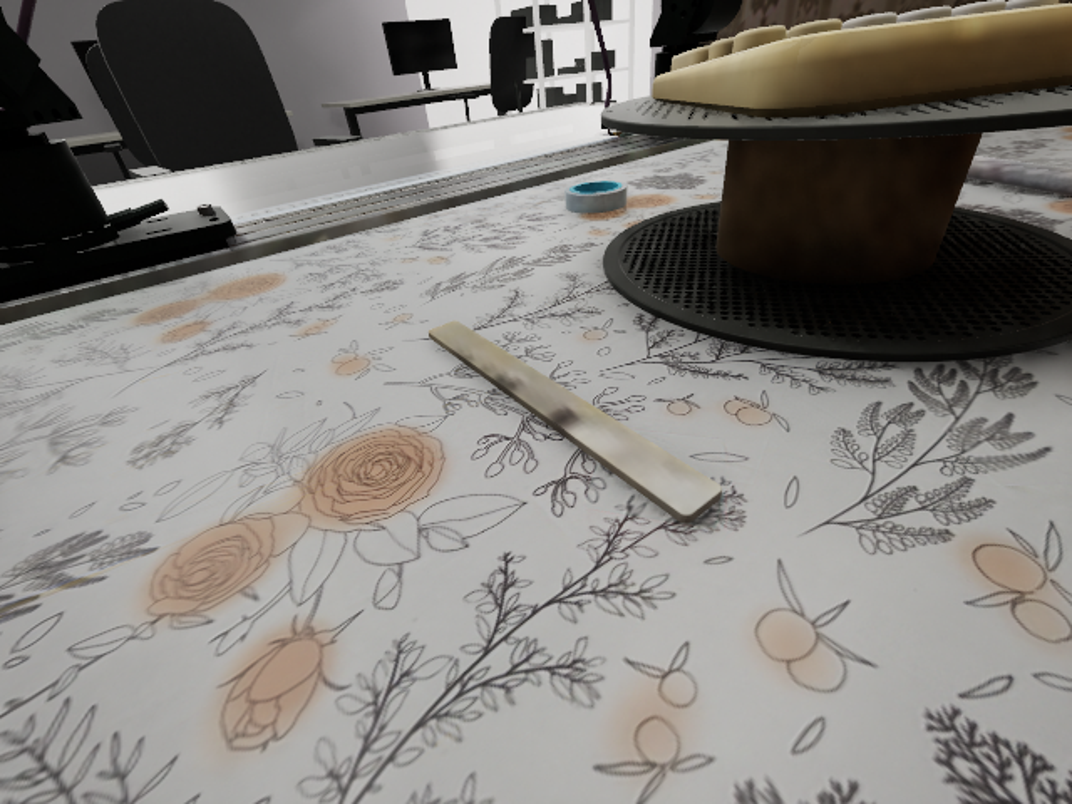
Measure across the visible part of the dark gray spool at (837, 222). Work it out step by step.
Real span ≈ 7.1 cm
Edge pixels: (835, 113), (841, 360)
Apparent span = √((841 − 835)² + (360 − 113)²) = 247 px
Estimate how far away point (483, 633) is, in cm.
9.3
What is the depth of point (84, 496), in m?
0.14
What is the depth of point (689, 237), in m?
0.26
